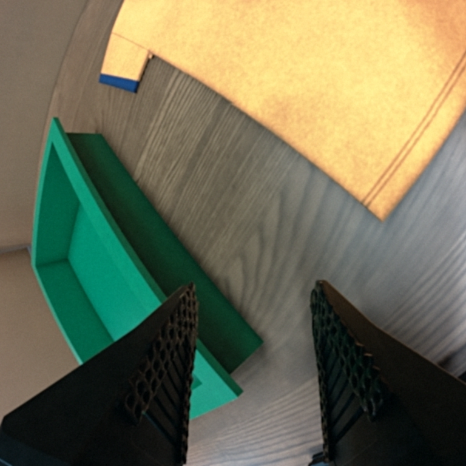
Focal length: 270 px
- Camera distance of the surface at (195,49)?
- Approx. 0.22 m.
- Is the gap between the fingertips and the surface at (63,321) smaller than 0.3 m? Answer yes or no.
- No.
- What movement along the gripper's own three axes takes its tips to the surface at (456,309)?
- Right: 0.14 m; down: 0.05 m; forward: 0.03 m.
- What side-to-side motion aligns the claw with the surface at (195,49)?
- Left: 0.05 m.
- wrist view, fingers at the surface at (195,49), up or down?
- Up.
